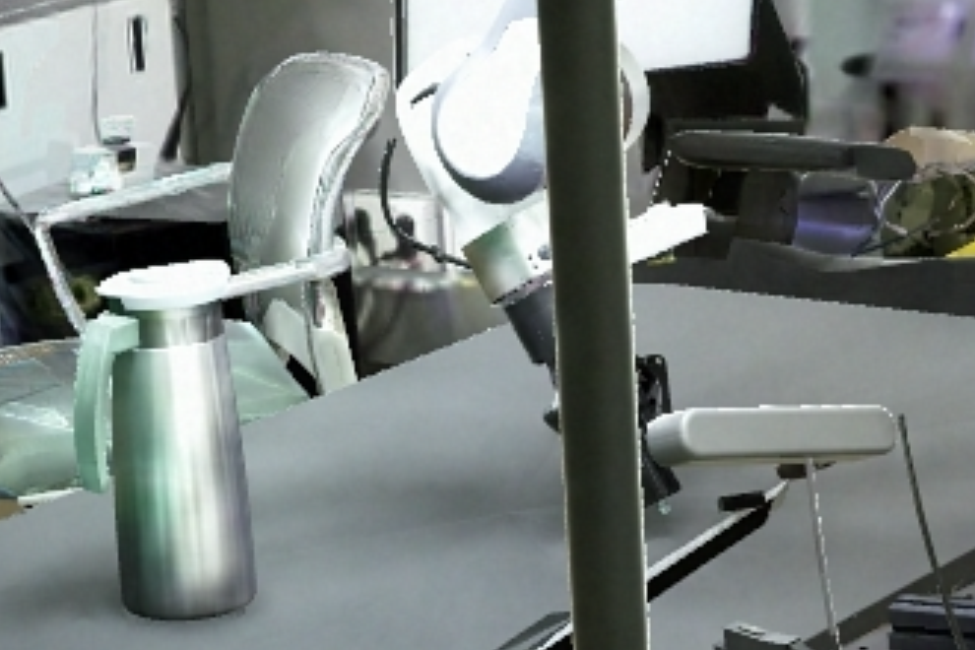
How long is the silver container at 187,471 in actual size in meters? Return JSON. -> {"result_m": 0.22}
open gripper how much for the silver container at 187,471 in meters? Return JSON. -> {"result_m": 0.12}
How far do you reckon the white lid at 155,296 is from the silver container at 187,471 in meters? Return JSON. -> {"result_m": 0.12}
